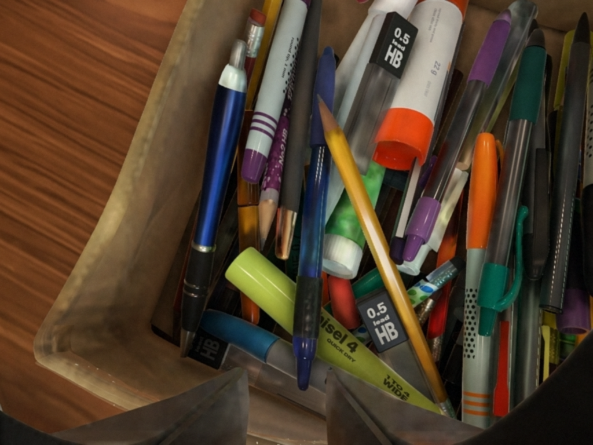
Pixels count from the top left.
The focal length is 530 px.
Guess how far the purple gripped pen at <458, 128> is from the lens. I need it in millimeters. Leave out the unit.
231

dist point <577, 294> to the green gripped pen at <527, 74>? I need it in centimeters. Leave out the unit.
9.4

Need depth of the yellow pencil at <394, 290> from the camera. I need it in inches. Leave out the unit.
8.8

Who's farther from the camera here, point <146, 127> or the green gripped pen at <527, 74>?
green gripped pen at <527, 74>

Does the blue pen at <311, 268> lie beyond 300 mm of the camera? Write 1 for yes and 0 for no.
0

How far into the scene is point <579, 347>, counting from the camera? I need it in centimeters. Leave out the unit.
2.0

